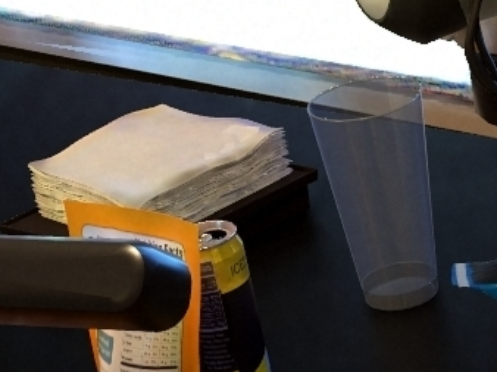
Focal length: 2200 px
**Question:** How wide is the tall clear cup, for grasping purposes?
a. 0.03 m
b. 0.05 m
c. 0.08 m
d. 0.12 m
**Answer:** c. 0.08 m

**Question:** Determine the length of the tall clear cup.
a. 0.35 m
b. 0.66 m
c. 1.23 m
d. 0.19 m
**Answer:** d. 0.19 m

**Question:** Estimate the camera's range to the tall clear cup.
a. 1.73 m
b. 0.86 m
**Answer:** a. 1.73 m

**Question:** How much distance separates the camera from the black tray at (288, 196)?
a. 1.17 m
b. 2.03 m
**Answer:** b. 2.03 m

